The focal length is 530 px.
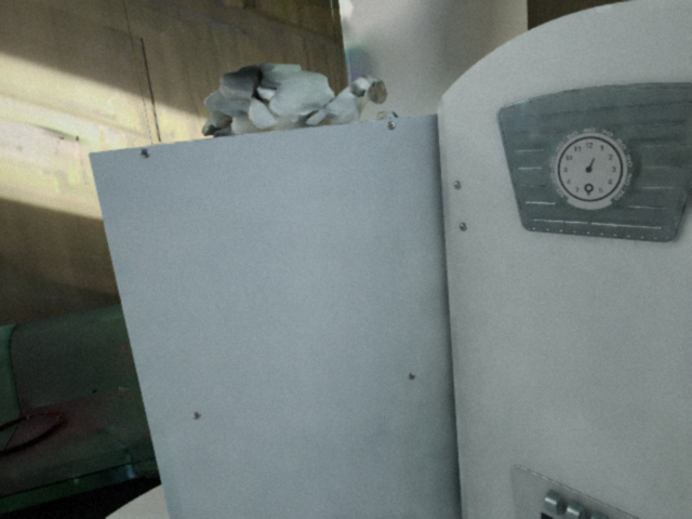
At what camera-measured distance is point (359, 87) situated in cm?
61.3

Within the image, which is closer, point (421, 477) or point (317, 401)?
point (317, 401)

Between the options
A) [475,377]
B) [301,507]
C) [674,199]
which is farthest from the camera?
[301,507]

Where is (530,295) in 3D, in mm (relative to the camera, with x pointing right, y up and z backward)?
(139, -27, -402)

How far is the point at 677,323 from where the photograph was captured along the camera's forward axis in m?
0.330

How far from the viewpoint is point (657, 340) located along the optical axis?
13.42 inches

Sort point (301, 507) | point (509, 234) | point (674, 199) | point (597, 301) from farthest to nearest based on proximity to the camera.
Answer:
point (301, 507) > point (509, 234) > point (597, 301) > point (674, 199)

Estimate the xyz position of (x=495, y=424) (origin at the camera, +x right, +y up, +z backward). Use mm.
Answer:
(129, -142, -459)

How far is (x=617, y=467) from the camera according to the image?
1.258ft

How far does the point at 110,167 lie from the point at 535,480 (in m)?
0.420

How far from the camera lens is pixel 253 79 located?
1.636 feet

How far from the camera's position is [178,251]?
1.380ft

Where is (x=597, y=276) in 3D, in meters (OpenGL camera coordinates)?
(0.170, -0.011, -0.360)

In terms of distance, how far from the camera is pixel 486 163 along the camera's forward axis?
0.403 metres

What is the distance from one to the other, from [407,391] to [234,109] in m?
0.366

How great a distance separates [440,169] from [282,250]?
0.482 ft

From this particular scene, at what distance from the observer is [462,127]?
0.410 metres

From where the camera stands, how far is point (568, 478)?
0.417 metres

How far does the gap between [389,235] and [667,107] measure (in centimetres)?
21.6

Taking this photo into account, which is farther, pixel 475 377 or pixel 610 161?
pixel 475 377

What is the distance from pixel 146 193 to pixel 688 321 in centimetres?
38.1

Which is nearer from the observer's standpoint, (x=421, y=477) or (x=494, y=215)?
(x=494, y=215)

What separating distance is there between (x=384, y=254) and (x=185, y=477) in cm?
26.2
